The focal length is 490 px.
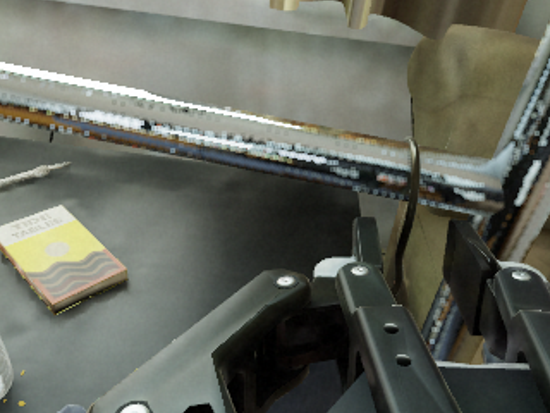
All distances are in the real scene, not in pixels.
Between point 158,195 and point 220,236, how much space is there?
0.14 meters

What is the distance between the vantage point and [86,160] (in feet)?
2.92

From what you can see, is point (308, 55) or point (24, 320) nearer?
point (24, 320)

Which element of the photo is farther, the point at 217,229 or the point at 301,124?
the point at 217,229

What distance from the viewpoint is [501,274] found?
12.0cm

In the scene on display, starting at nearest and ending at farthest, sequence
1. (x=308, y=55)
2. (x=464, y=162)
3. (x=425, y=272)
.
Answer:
(x=464, y=162)
(x=425, y=272)
(x=308, y=55)

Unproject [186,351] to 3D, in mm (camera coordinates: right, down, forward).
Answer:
(-16, 27, 97)

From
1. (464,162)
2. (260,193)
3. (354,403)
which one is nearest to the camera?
(354,403)

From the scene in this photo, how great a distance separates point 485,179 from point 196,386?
117 mm

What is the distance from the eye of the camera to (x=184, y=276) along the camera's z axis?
2.257ft

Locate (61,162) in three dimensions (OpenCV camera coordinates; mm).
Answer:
(-359, -75, 877)

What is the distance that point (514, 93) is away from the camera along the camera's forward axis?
765 mm

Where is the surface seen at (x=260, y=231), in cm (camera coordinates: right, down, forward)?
(-2.1, 3.8, 77.9)

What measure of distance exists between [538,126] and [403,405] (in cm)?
10.6

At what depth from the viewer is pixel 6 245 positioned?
0.68 meters

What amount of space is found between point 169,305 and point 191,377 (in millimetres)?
575

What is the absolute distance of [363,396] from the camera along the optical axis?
0.09 meters

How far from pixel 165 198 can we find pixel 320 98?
0.53 metres

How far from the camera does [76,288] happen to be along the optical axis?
630 mm

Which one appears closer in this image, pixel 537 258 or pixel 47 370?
pixel 47 370

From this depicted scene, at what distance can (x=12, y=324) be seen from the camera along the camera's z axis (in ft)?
1.98

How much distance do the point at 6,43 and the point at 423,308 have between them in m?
1.01

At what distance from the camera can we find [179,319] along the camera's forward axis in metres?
0.63
